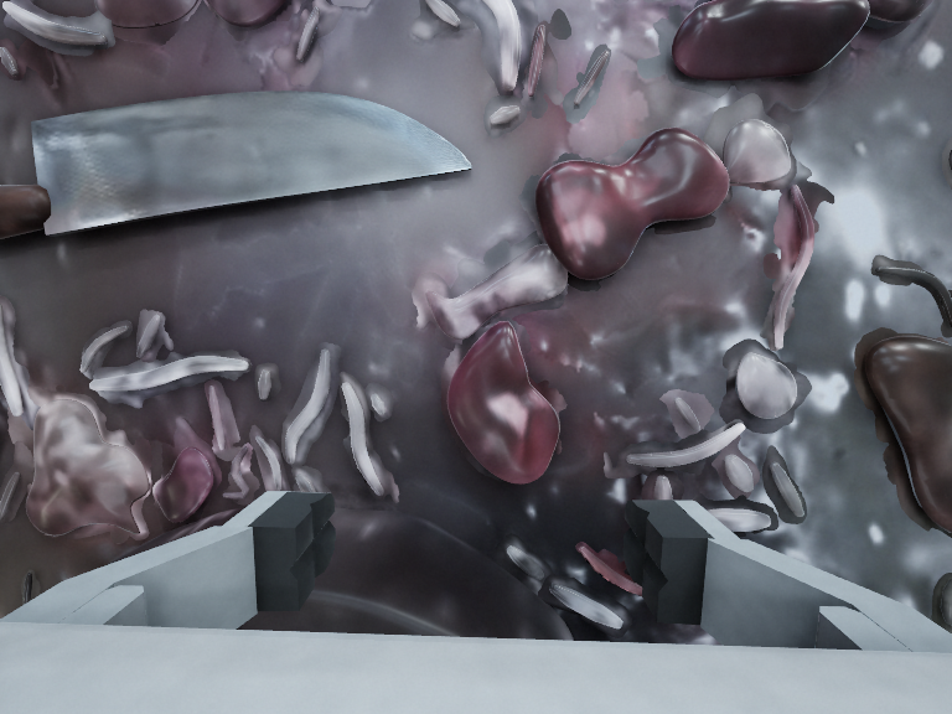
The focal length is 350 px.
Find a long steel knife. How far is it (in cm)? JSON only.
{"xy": [232, 169], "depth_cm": 16.1}
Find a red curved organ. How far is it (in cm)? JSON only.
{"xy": [498, 420], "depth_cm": 16.1}
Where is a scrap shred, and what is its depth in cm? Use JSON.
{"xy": [801, 198], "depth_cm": 15.6}
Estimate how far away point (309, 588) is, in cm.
7.4
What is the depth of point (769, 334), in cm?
16.6
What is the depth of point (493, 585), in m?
0.166
